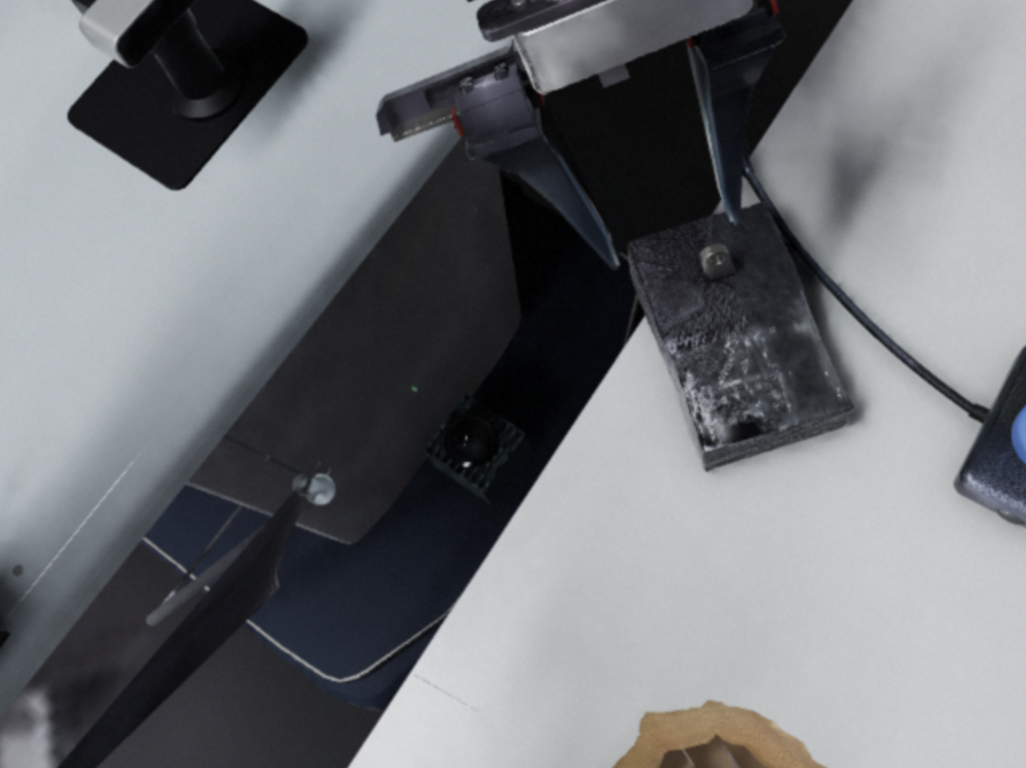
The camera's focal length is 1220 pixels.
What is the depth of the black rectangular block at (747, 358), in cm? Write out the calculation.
Real size ≈ 10.8 cm
Edge pixels: (697, 220), (780, 447)
Size in the image = √((780 − 697)² + (447 − 220)²) = 242 px
Depth = focal length × real size ÷ size in the image = 1220 × 10.8 ÷ 242 = 54.4 cm
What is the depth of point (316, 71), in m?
0.63
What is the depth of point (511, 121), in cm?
42.8
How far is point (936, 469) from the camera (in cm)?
52.4
